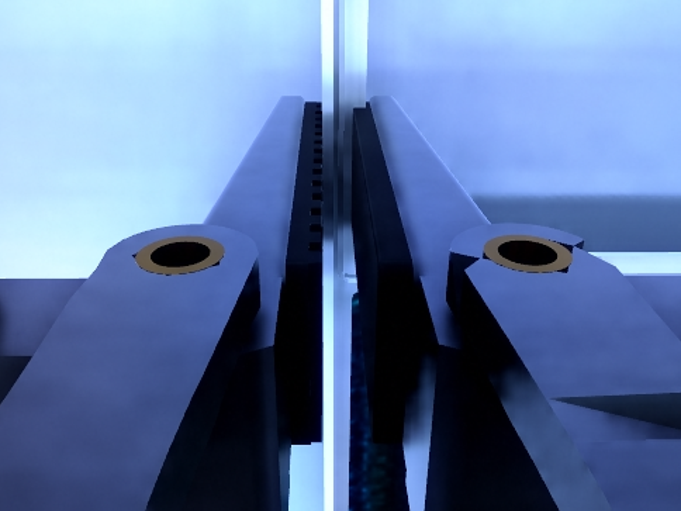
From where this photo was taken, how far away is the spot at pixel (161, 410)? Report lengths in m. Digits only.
0.029
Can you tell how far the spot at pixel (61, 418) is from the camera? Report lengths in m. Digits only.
0.029
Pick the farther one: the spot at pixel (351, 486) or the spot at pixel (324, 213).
spot at pixel (351, 486)
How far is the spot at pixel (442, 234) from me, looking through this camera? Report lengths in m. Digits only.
0.059
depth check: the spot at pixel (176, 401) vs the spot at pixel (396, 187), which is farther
spot at pixel (396, 187)
